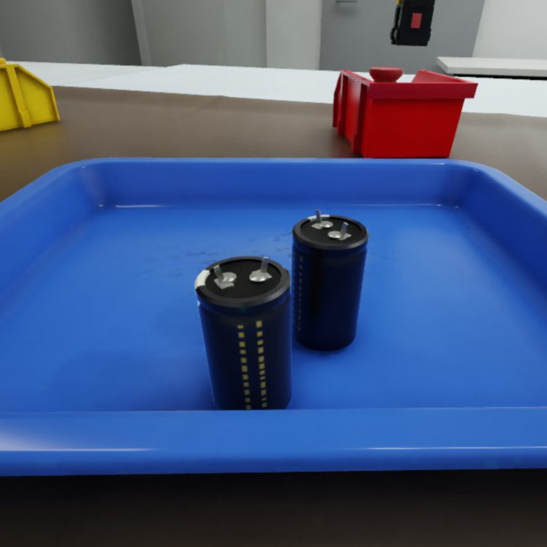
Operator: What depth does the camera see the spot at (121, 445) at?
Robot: 101 mm
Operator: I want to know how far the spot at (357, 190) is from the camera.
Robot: 313 mm
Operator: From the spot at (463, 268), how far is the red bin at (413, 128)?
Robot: 242 mm
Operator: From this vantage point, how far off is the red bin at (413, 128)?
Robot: 420 mm
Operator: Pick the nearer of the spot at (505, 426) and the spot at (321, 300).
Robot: the spot at (505, 426)
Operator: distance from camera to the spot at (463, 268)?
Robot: 233 mm
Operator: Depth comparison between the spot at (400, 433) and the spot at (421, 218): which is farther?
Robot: the spot at (421, 218)
